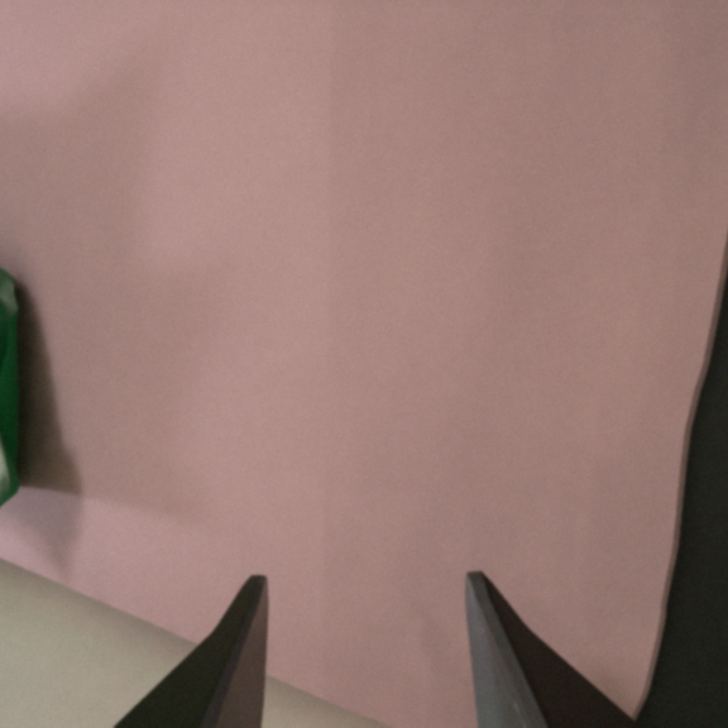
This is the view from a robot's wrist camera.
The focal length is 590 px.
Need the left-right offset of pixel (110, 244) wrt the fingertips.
left 5.7 in
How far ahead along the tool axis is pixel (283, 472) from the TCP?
6.2 in
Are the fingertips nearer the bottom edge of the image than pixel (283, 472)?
yep
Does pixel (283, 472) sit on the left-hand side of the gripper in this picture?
yep
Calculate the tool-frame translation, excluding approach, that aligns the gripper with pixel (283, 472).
left 1.7 in, then down 0.6 in
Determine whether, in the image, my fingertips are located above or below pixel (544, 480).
below
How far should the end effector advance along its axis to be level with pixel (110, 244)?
7.6 in
